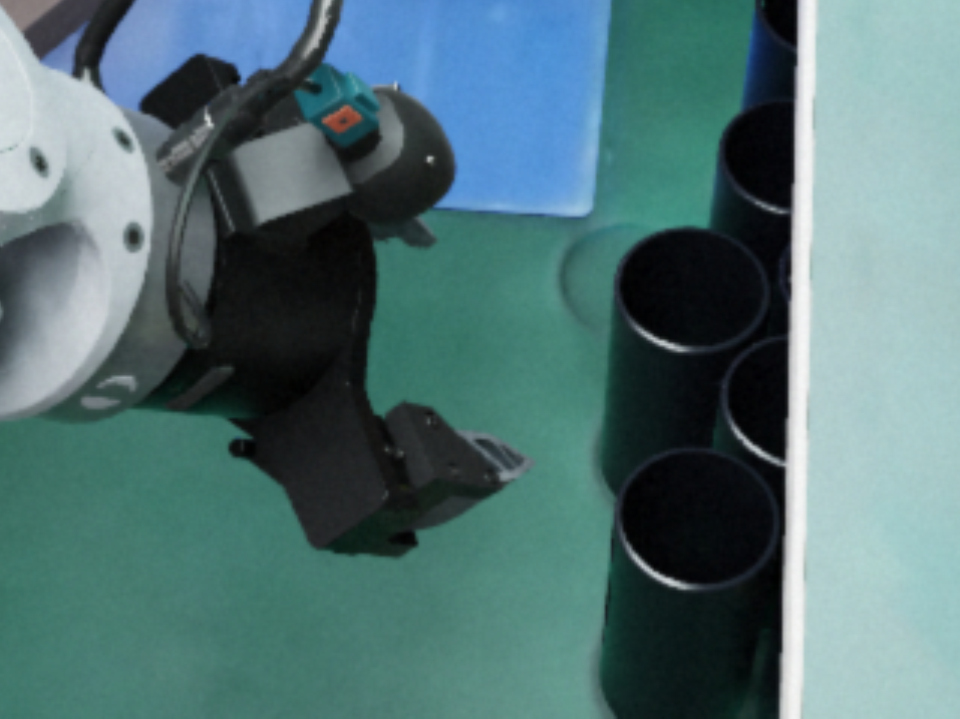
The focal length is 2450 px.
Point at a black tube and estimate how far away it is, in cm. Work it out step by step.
Location: (693, 609)
Endpoints: (608, 578), (766, 592)
Span in pixels = √((766 − 608)² + (592 − 578)²) = 159 px
Actual span ≈ 5.0 cm
Distance from the camera = focal length × actual span / span in pixels = 2450 × 5.0 / 159 = 77.0 cm
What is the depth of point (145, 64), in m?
1.011
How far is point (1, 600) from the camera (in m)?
0.869
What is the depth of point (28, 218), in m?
0.494
